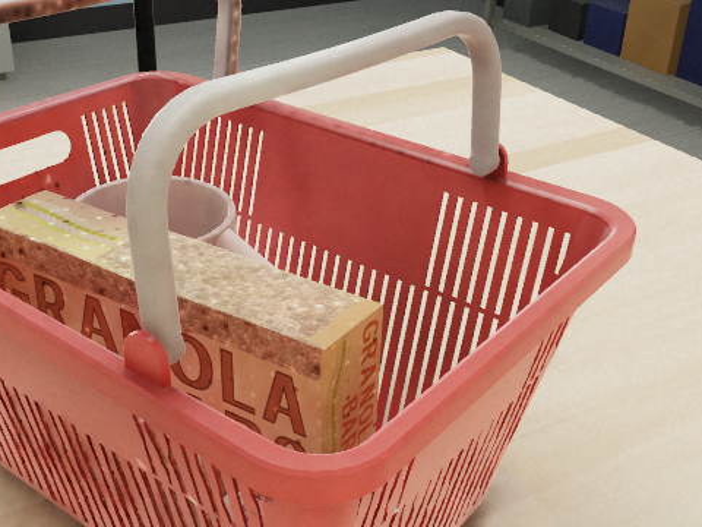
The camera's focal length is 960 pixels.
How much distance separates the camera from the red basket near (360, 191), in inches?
17.3
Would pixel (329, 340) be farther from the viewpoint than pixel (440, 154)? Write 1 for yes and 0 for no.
0
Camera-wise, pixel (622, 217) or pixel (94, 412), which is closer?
pixel (94, 412)
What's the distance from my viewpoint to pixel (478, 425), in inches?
13.5
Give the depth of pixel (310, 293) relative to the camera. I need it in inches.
13.2
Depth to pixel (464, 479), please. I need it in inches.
14.6
